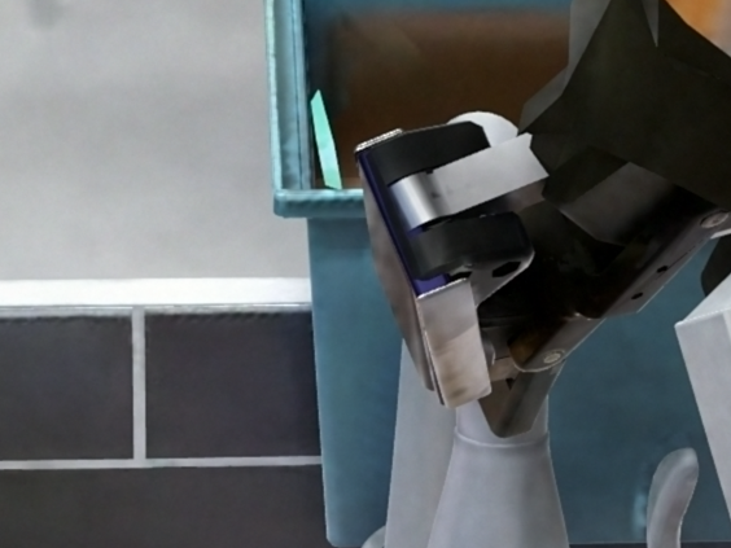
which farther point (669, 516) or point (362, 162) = point (669, 516)
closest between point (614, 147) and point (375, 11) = point (614, 147)
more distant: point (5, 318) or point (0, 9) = point (0, 9)
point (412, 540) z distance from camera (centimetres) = 102.9
